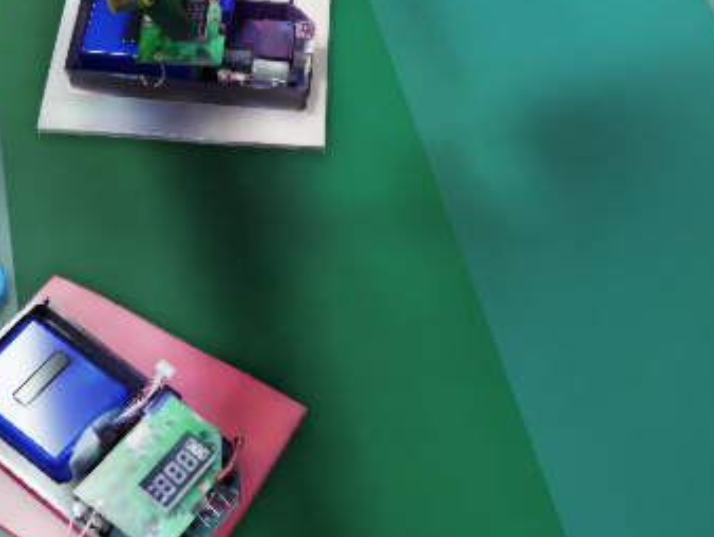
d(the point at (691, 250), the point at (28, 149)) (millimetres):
548
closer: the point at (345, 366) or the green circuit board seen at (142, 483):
green circuit board seen at (142, 483)
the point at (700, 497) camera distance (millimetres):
779
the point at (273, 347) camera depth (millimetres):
804
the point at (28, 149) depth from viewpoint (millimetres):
868
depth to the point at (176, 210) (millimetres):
853
